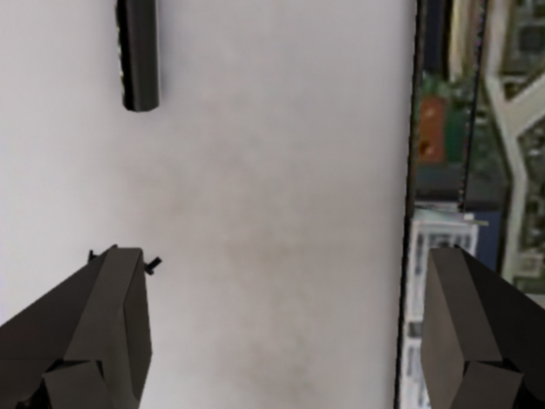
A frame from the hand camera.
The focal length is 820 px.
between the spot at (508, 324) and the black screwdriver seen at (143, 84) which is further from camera The black screwdriver seen at (143, 84)
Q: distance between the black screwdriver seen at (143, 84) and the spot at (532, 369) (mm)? 115 millimetres
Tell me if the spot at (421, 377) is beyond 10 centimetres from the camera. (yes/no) Yes
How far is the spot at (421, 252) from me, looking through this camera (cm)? 20 centimetres
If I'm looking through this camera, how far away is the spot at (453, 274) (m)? 0.15 metres
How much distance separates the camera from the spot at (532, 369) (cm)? 12 centimetres
